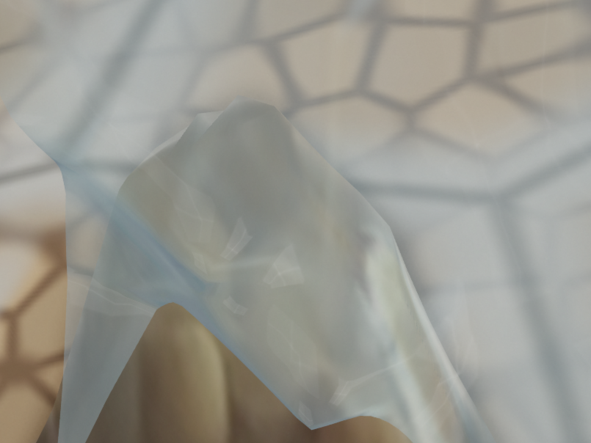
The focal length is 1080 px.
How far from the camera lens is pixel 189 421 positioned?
0.10 metres

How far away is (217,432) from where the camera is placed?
95 mm

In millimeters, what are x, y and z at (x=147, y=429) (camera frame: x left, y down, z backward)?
(14, 19, -98)

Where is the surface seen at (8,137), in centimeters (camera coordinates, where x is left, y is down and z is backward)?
(3.4, -1.0, -12.6)

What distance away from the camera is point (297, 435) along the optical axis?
9.3 centimetres

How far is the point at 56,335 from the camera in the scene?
0.12m

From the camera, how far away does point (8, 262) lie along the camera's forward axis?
0.12 m

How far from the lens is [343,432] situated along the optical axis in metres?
0.09

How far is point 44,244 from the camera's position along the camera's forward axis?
0.12 metres

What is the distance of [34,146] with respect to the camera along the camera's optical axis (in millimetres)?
125

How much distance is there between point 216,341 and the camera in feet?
0.32

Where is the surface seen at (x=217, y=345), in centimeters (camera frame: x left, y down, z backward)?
(0.7, 1.1, -9.6)
